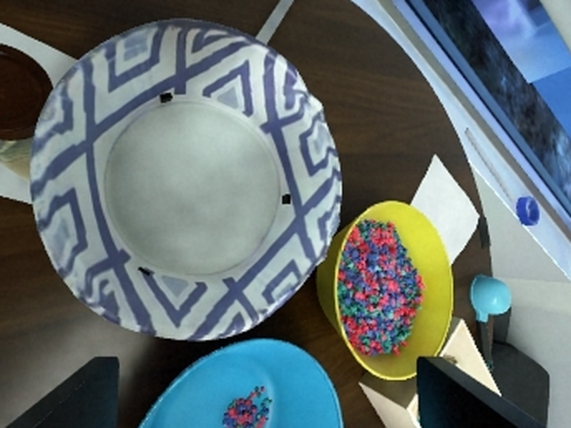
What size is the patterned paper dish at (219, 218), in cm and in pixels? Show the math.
Physical size ~ 14.7 cm
Opposite edges: (185, 18), (185, 339)
Size in the image = 339 - 18 = 321 px
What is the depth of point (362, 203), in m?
0.367
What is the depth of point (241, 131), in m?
0.178
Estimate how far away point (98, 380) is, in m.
0.069
